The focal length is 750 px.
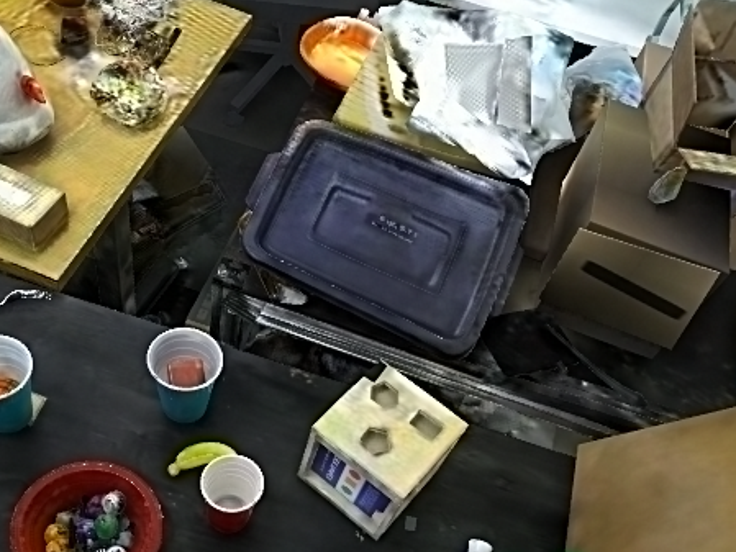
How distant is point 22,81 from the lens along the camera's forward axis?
115.0 centimetres

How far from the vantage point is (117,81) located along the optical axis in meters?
1.35

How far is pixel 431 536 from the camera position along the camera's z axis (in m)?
0.97

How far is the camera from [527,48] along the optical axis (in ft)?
3.70

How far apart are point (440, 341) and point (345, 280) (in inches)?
6.07

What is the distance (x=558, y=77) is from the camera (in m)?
1.22

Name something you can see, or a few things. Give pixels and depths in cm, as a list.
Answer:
- dark plastic bin lid [423, 261]: 110.5 cm
- red bowl [68, 485]: 86.9 cm

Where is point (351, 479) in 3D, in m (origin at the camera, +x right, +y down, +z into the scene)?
(-0.022, 0.259, 0.925)

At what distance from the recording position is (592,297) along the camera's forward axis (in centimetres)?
108.5

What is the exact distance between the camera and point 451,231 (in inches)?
44.78

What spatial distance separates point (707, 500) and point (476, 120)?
1.967 feet

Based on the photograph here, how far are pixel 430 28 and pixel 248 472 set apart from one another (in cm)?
77.2

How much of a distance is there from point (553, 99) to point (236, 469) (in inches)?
28.21

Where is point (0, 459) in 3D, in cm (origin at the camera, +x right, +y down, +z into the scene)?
(-47.9, 23.7, 90.7)

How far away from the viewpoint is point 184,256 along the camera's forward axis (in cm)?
213.6
